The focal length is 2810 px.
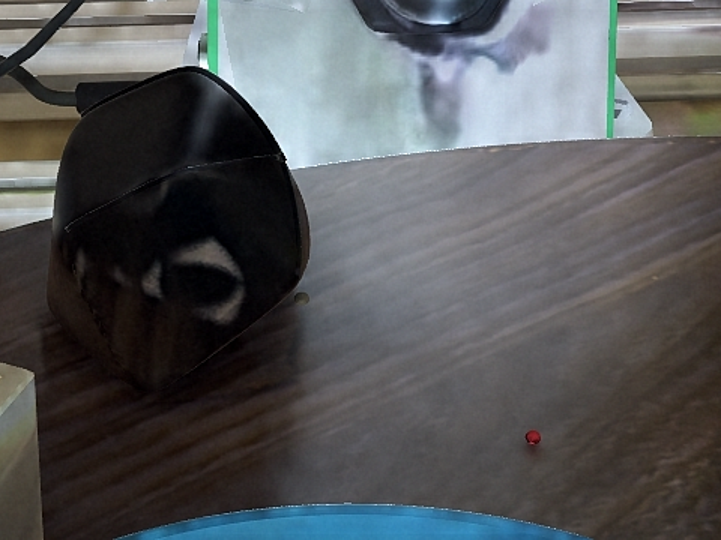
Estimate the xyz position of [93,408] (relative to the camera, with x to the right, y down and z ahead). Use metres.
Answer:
(-0.057, 0.030, 0.598)

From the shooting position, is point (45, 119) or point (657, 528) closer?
point (657, 528)

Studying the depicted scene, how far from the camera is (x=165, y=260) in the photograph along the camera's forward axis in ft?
1.933

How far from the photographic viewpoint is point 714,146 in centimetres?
69.5

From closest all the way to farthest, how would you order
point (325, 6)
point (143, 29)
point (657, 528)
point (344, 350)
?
point (657, 528) < point (344, 350) < point (325, 6) < point (143, 29)

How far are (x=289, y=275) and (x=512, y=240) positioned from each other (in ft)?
0.263

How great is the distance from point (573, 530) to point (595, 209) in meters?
0.121

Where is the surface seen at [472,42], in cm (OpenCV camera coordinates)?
(3.9, -7.9, 97.6)

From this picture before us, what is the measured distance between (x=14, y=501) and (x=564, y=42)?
53.0cm

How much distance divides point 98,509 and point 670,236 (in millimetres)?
165

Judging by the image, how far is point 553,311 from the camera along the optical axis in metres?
0.634

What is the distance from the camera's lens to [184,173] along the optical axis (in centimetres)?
58.2

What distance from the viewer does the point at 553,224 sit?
664 mm

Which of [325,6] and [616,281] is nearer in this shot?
[616,281]

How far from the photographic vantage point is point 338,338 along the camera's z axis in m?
0.623

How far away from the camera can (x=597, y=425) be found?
599 mm

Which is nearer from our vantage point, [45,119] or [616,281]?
[616,281]

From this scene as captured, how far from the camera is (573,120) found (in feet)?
3.355

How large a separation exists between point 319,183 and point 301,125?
1.075 feet

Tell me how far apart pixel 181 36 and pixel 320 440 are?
0.594 m

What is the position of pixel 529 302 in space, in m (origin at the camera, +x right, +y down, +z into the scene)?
(0.038, 0.007, 0.636)

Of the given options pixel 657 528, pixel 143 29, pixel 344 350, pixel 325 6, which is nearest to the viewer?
pixel 657 528

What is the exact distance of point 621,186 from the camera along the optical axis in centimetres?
67.8
